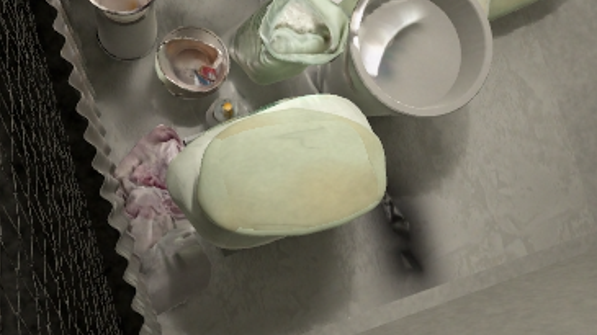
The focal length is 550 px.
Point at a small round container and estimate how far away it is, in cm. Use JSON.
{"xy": [184, 62], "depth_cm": 225.6}
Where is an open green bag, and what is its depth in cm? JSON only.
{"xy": [290, 48], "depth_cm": 199.1}
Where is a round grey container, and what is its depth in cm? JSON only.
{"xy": [419, 54], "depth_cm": 205.2}
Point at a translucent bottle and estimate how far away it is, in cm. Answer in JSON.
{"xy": [215, 113], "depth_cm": 218.6}
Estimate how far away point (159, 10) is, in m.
2.44
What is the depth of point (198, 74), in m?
2.23
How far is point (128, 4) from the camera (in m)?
1.97
